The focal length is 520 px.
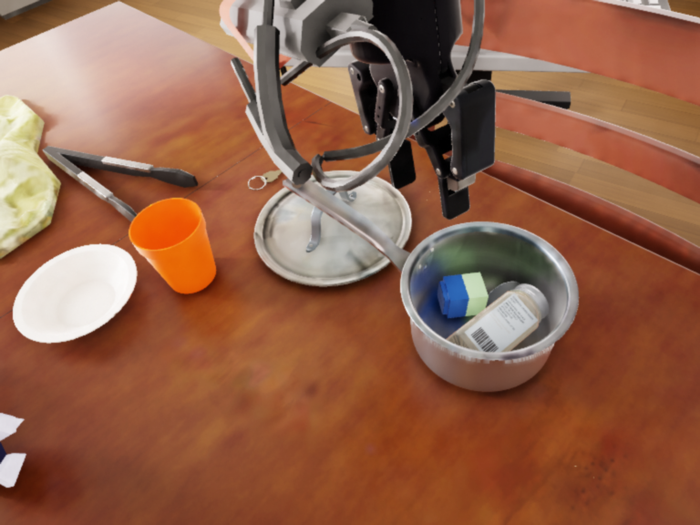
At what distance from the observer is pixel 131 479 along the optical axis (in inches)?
18.66

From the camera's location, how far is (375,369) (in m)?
0.520

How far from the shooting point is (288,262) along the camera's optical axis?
61.1 cm

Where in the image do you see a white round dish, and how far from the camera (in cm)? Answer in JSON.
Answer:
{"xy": [59, 283], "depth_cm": 62.3}

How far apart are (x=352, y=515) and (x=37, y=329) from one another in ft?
1.281

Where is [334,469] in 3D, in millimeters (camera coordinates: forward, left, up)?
(461, 14, -183)

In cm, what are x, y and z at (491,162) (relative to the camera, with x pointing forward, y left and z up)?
(34.5, -9.4, 6.6)

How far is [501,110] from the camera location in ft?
2.301

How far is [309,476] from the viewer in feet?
1.507

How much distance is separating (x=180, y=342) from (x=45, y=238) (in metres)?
0.286

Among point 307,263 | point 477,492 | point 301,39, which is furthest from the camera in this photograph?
point 307,263

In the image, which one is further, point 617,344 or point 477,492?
point 617,344

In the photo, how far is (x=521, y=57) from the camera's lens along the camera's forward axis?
2.816 ft

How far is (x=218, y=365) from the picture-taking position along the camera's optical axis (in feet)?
1.780

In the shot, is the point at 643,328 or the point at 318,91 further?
the point at 318,91

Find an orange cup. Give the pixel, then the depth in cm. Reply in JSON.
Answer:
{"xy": [188, 246], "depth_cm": 54.6}

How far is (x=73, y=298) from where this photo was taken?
0.618 meters

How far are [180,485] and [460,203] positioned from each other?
0.346 metres

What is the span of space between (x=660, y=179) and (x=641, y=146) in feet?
0.146
